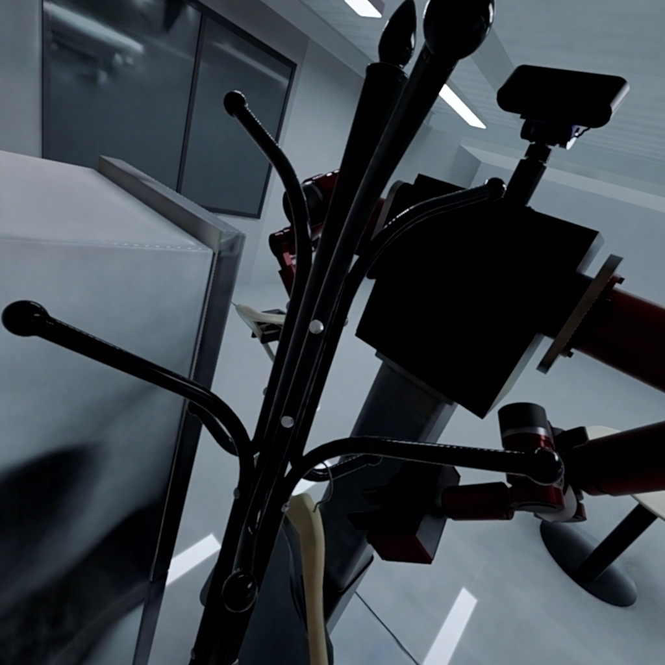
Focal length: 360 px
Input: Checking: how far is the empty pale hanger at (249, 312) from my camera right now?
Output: 771mm
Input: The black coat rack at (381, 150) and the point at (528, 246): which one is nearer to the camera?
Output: The black coat rack at (381, 150)
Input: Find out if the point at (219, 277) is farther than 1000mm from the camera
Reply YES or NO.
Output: NO
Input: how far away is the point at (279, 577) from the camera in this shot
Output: 573mm
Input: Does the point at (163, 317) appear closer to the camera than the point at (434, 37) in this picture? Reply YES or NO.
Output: NO
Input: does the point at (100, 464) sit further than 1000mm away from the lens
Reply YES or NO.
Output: NO
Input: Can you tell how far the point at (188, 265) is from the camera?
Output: 505mm
